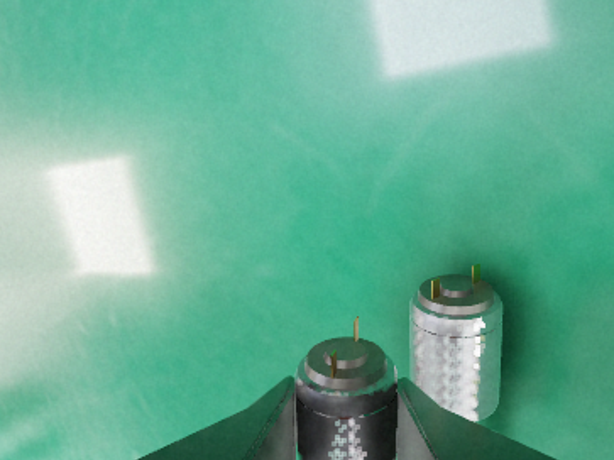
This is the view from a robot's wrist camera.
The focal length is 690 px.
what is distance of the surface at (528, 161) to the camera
approx. 16.5 cm

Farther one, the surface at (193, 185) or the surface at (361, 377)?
the surface at (193, 185)

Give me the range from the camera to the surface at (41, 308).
approx. 37.7 cm

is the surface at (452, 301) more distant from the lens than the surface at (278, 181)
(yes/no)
no

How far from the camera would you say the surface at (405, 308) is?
approx. 20.6 cm

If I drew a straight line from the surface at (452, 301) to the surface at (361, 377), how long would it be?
approx. 4.4 cm

